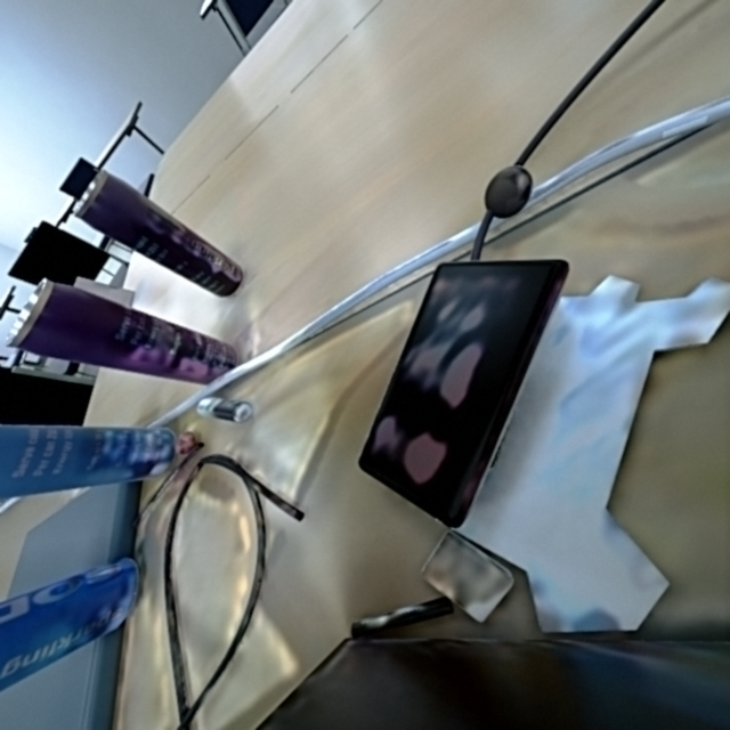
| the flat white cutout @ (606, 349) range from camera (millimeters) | 103 |
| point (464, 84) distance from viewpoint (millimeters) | 213 |
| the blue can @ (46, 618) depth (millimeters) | 158 |
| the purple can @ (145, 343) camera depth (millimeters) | 172 |
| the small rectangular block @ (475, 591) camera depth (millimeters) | 98 |
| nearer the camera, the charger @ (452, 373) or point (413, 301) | charger @ (452, 373) |
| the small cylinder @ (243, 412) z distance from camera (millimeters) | 194 |
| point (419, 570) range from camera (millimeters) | 116 |
